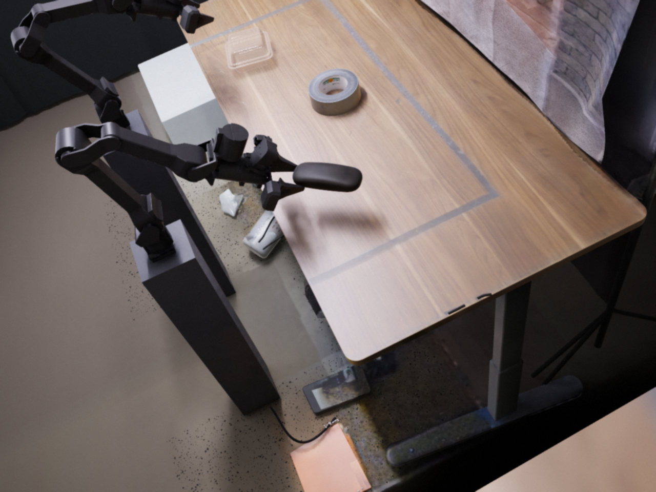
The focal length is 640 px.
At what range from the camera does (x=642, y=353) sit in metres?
2.095

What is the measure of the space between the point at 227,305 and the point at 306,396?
0.538 metres

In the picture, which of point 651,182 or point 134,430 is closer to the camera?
point 651,182

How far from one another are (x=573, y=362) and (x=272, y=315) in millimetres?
1085

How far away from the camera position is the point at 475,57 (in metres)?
1.788

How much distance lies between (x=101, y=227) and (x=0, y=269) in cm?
47.8

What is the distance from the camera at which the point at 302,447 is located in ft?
6.930

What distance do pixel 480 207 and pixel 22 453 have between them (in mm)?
1865

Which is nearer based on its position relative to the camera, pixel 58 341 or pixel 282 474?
pixel 282 474

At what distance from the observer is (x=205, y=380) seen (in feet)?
7.647

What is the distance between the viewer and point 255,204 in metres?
2.798

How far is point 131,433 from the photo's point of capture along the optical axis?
89.00 inches

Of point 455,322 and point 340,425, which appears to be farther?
point 455,322

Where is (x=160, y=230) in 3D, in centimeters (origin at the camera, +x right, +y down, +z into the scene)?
(-39.2, -3.5, 148.8)

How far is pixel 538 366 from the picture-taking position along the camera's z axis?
2135mm

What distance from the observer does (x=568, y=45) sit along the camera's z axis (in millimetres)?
1344

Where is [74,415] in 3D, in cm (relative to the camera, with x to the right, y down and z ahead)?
(-93.5, 62.4, 234.5)
